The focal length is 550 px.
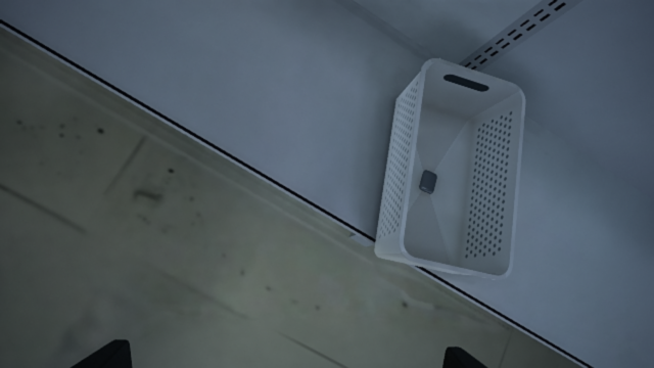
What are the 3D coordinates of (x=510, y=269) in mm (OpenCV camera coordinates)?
(215, 100, 642)

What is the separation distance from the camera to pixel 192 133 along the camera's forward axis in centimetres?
66.3

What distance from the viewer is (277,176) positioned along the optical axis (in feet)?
2.249

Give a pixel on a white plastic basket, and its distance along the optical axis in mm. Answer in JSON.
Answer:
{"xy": [441, 230], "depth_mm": 739}

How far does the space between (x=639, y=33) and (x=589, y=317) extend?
1.322ft

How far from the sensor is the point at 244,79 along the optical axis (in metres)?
0.698

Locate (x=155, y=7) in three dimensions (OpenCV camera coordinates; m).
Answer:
(-0.213, -0.219, 0.681)

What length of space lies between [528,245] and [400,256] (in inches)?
10.02

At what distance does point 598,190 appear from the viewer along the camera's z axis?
2.752 feet

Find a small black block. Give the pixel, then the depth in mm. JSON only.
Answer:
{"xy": [428, 176], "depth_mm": 740}

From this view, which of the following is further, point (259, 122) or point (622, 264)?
point (622, 264)

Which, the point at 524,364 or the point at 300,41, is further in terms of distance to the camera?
the point at 524,364

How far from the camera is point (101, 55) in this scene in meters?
0.649

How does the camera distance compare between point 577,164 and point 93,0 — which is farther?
point 577,164

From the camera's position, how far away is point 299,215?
80.3 cm

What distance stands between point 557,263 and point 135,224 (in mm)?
594

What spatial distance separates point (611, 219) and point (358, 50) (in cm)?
46.5

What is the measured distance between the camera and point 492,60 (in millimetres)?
753

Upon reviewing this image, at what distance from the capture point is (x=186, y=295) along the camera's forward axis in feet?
2.399
